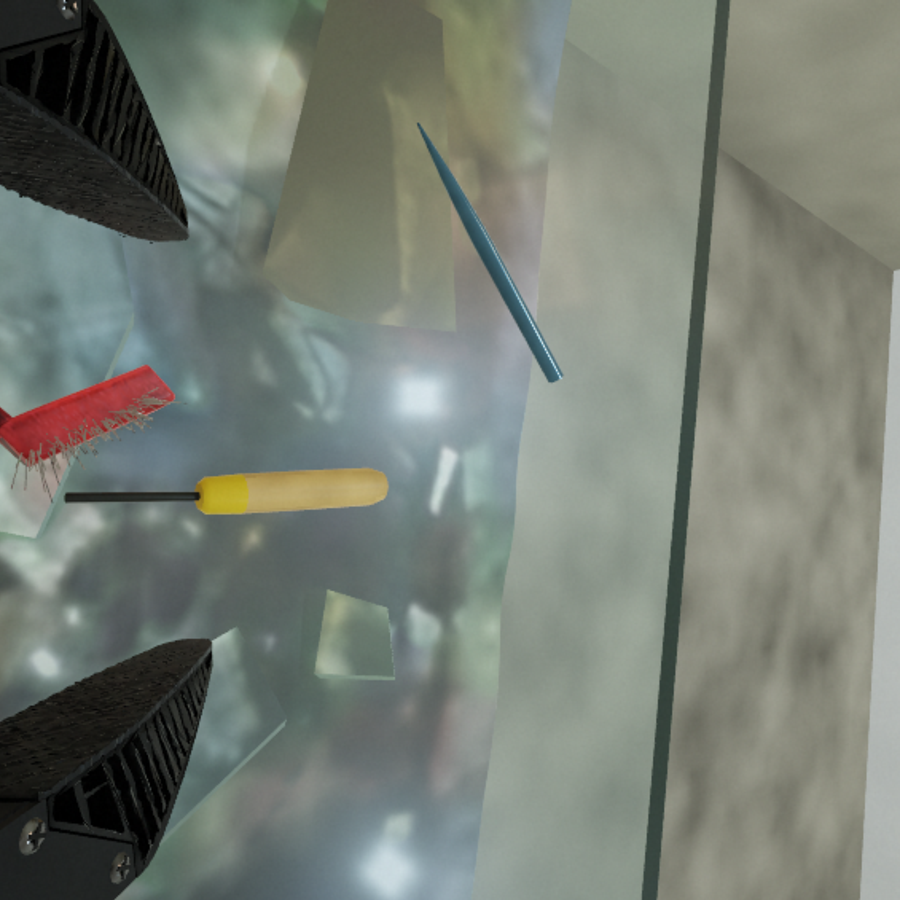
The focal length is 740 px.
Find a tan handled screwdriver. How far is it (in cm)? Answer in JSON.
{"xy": [362, 486], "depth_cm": 25.0}
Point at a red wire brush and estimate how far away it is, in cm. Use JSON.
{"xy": [19, 437], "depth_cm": 18.2}
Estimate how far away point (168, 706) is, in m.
0.144
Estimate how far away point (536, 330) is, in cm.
31.2
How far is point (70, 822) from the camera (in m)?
0.116
